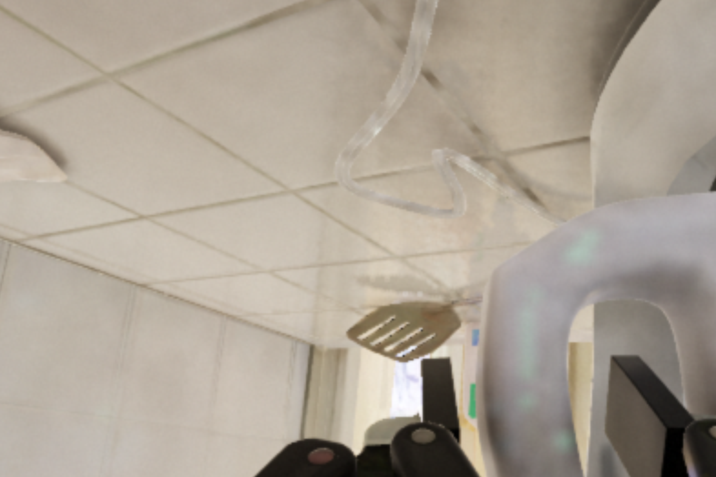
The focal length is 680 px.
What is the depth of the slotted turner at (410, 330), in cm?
57.7
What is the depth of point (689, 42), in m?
0.158
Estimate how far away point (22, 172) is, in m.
0.331
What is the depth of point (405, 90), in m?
0.207
